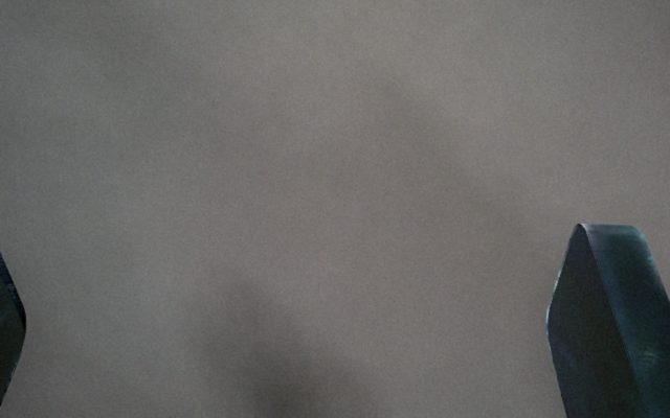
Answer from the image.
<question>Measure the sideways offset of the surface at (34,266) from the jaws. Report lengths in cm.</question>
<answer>5.5 centimeters to the left to line up with the surface at (34,266).</answer>
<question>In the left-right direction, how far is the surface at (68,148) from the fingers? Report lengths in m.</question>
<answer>For the surface at (68,148): 0.049 meters to the left.</answer>
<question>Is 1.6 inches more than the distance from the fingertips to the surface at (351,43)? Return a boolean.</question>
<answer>false</answer>
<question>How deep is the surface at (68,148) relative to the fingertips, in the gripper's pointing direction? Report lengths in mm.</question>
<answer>Around 46 millimeters forward.</answer>
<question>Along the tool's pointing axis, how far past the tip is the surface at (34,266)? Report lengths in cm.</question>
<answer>2.8 centimeters or so.</answer>
